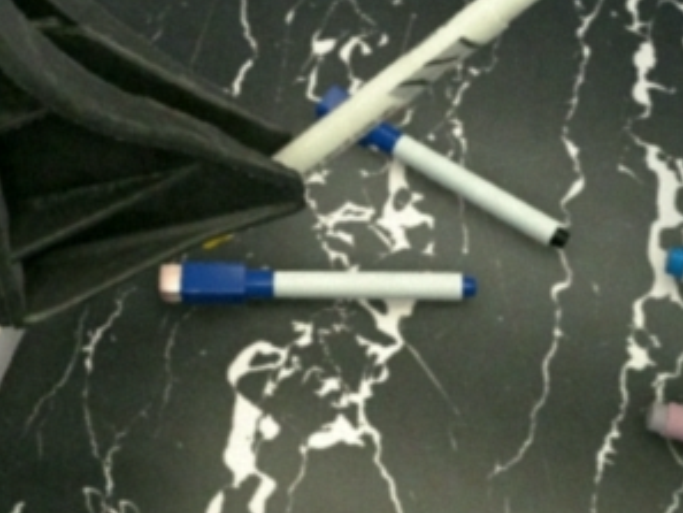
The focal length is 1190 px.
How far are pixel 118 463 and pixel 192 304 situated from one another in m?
0.062

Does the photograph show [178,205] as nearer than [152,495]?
Yes

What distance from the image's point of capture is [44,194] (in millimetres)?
283

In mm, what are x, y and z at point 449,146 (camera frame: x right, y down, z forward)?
(42, -43, 460)

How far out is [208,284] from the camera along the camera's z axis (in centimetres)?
42.4

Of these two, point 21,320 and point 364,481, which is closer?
point 21,320

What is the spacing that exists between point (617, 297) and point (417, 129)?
0.099m

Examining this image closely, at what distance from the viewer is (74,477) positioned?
0.409m

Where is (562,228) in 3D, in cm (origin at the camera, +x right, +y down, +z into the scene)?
(8.1, -1.0, 43.9)

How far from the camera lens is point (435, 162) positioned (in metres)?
0.445

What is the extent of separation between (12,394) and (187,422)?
0.207ft

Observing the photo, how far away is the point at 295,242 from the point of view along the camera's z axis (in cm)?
44.4

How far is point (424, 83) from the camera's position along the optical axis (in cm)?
29.4

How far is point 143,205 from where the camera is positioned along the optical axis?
296 mm

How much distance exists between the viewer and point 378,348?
0.428 m

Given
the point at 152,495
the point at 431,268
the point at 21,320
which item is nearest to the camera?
the point at 21,320

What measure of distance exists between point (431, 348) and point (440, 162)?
2.77 inches

